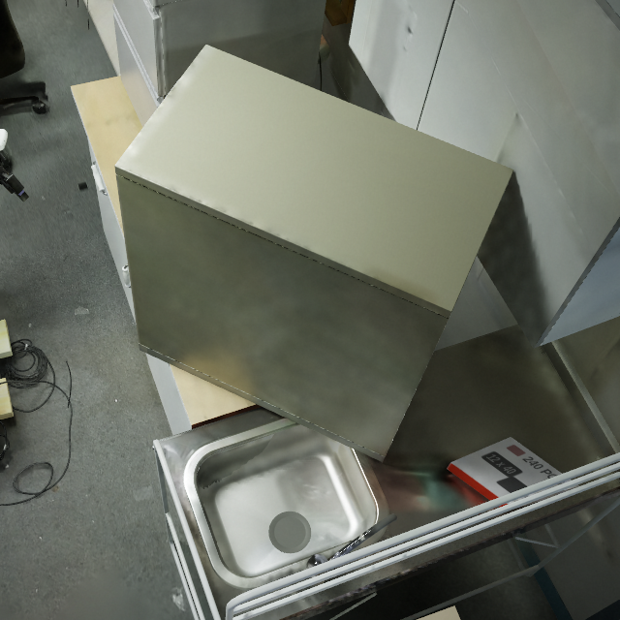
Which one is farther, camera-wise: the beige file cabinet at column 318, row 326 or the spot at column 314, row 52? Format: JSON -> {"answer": "spot at column 314, row 52"}
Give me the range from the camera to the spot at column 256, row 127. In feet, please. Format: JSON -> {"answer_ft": 6.1}
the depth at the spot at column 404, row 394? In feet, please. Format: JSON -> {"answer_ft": 6.6}
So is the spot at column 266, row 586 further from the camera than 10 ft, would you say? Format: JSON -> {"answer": false}
